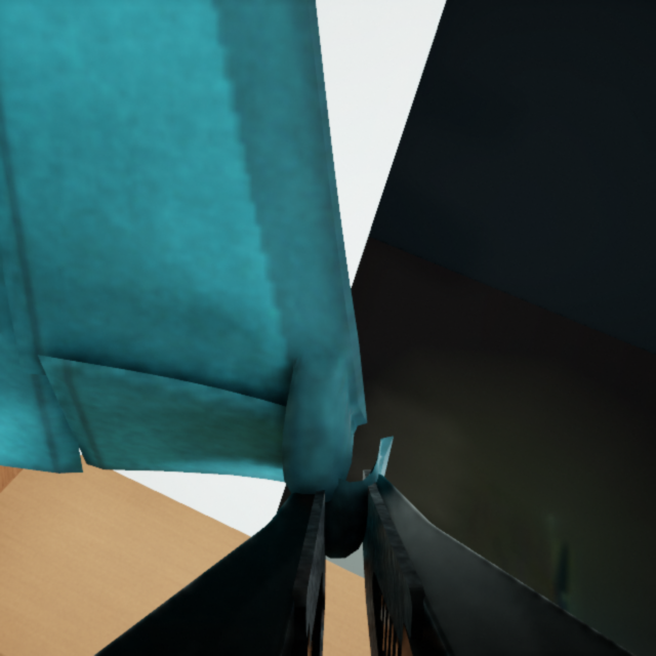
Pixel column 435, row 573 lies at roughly 7.4 centimetres from the camera.
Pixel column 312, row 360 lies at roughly 11.1 centimetres from the camera.
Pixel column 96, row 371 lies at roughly 11.4 centimetres from the camera.
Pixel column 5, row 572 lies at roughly 74.5 centimetres from the camera.
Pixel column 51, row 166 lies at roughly 10.1 centimetres from the camera.
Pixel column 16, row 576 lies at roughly 74.4 centimetres from the camera.
